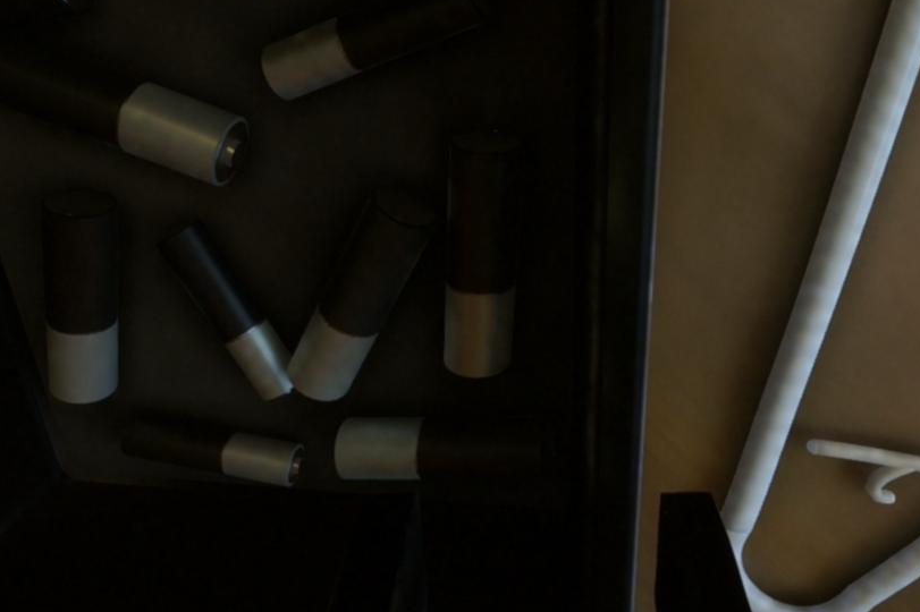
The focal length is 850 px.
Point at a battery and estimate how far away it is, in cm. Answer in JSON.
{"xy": [83, 290], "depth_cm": 18.4}
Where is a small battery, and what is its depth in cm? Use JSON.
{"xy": [236, 308], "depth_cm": 18.6}
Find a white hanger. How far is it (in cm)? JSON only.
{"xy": [782, 399], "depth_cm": 18.1}
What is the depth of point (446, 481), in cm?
21.1
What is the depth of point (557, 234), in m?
0.175
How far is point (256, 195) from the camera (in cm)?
18.1
